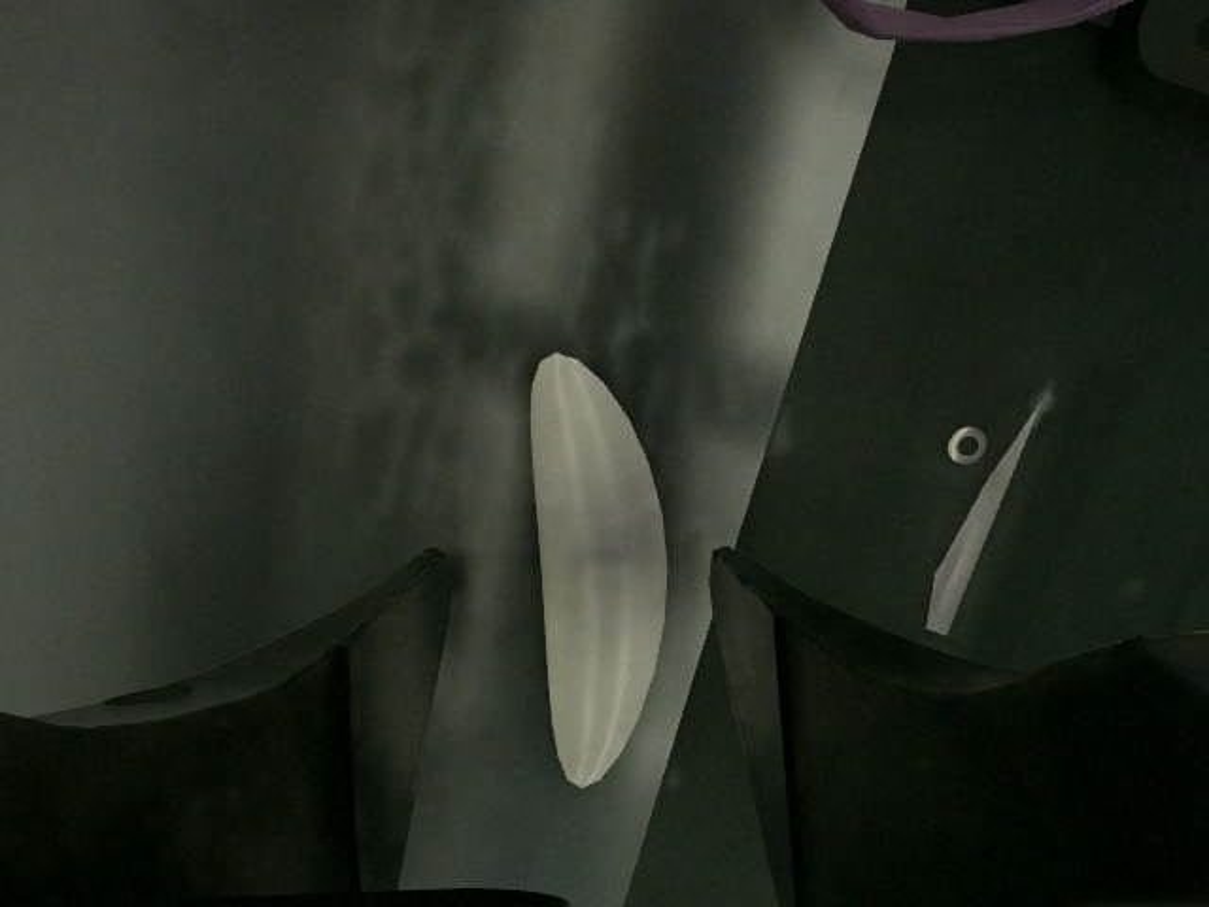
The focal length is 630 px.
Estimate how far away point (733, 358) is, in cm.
15.3
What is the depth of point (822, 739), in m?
0.090
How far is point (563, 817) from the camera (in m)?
0.183
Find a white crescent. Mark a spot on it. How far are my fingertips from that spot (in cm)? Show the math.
Where the fingertips would meet: at (578, 544), depth: about 14.1 cm
White crescent: at (611, 524), depth: about 15.1 cm
Forward = object depth - fingertip depth = 15.1 - 14.1 = 1.0 cm
Right of the fingertips: about 0.7 cm
Down from the fingertips: about -0.3 cm
Straight-line distance = sqrt(forward^2 + right^2 + down^2) = sqrt(1.0^2 + 0.7^2 + (-0.3)^2) = 1.3 cm
